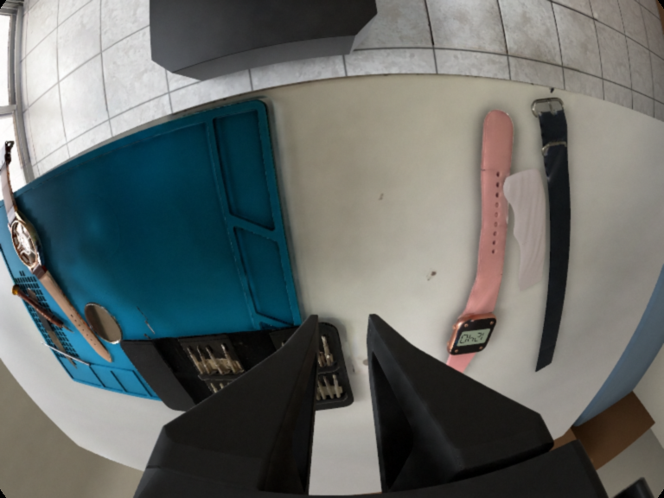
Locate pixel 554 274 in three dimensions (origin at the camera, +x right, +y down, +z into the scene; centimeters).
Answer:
(17.9, 2.1, 17.8)

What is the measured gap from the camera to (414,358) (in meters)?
0.06

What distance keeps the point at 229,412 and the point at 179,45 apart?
0.83 metres

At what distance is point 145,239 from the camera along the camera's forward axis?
0.528 feet

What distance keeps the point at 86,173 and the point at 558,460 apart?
0.817 feet

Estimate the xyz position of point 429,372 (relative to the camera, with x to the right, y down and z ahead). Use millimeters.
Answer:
(21, 27, 55)

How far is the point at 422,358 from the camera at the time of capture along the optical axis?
2.46 inches

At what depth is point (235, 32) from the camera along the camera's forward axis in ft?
1.73

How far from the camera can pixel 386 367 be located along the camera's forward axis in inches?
2.81

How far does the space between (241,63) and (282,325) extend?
783mm

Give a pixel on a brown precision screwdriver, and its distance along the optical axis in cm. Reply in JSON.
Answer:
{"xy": [54, 320], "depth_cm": 18.7}

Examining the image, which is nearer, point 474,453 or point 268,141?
point 474,453

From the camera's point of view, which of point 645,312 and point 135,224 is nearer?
point 135,224

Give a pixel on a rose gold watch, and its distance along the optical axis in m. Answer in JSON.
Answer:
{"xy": [104, 353], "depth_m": 0.209}

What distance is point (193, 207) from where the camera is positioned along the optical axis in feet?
0.50

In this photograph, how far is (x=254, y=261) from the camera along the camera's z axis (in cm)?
16.9

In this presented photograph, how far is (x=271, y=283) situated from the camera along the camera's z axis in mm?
176

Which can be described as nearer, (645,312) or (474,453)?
(474,453)

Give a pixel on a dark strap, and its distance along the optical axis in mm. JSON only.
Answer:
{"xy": [555, 304], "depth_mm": 191}

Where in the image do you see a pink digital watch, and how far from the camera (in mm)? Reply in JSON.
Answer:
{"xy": [466, 331], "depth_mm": 188}

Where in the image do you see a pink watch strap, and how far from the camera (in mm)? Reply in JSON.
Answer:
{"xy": [501, 122], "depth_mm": 131}

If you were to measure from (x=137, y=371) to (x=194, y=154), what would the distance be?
0.750 feet
